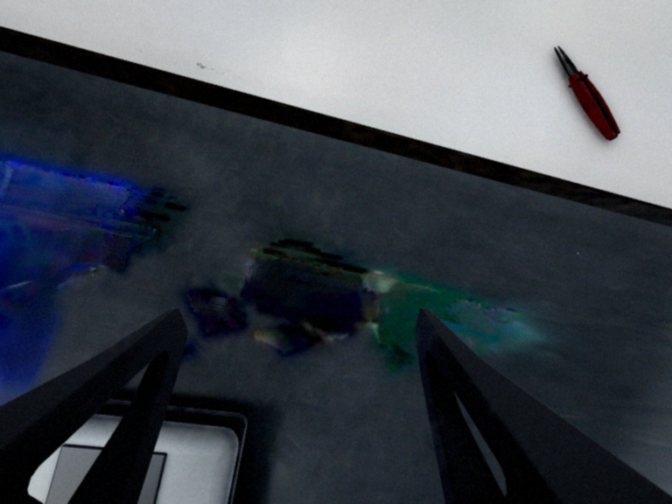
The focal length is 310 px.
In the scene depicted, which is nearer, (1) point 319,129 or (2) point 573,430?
(2) point 573,430

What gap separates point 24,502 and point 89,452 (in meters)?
0.792

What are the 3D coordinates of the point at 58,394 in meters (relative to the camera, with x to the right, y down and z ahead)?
(-0.062, 0.032, 0.070)

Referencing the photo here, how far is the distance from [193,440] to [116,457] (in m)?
0.716

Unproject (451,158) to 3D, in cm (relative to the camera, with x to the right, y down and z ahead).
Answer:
(9.6, -7.7, 25.7)

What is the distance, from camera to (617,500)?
4.7 centimetres

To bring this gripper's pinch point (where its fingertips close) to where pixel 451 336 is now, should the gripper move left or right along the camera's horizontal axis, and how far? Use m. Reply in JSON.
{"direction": "right", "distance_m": 0.049}

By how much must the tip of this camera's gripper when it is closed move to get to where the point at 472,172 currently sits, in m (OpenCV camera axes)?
(0.133, -0.095, 0.154)

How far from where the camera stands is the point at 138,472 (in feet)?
0.309

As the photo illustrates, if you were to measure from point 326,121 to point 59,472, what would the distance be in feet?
2.761

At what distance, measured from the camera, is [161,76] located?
0.221m

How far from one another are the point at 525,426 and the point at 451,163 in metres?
0.238

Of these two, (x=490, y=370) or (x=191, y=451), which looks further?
(x=191, y=451)

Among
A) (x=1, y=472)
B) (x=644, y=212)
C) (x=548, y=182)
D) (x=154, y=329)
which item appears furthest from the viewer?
(x=644, y=212)

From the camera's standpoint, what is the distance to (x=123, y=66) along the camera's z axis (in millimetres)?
218

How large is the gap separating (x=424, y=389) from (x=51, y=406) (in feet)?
0.338

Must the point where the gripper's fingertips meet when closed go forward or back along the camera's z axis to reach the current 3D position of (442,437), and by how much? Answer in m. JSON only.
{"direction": "back", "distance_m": 0.024}

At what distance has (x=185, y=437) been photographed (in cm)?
67.2

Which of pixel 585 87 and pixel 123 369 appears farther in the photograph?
pixel 585 87

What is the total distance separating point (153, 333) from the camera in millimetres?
99

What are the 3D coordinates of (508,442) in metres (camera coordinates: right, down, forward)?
(0.033, 0.037, 0.060)

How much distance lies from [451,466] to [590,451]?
1.82 inches

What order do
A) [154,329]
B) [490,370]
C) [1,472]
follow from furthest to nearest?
[154,329] → [490,370] → [1,472]

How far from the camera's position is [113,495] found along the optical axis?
87 millimetres

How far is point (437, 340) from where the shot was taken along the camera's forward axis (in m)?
0.095

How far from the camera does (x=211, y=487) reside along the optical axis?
65.5 cm

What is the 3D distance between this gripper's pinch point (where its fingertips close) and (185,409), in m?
0.836
